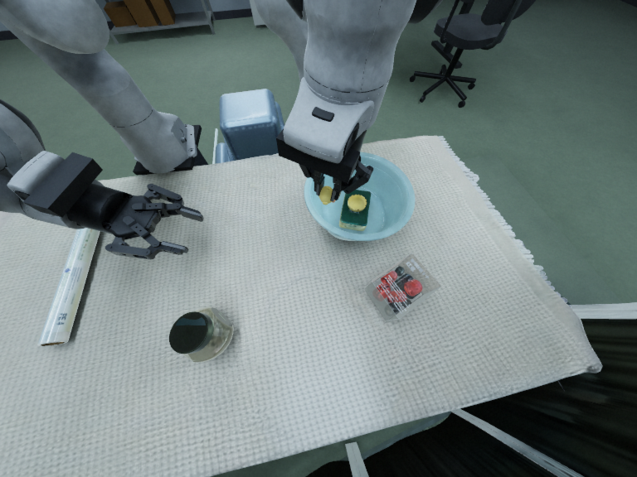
[request] The clear plastic box @ (389, 290) — how long is it?
[reply] 12.8 cm
[request] Between the glass jar @ (220, 327) and the clear plastic box @ (389, 290), what's the distance?
[reply] 31.9 cm
[request] What is the distance between the camera and the glass jar @ (220, 327)?
[reply] 36.5 cm
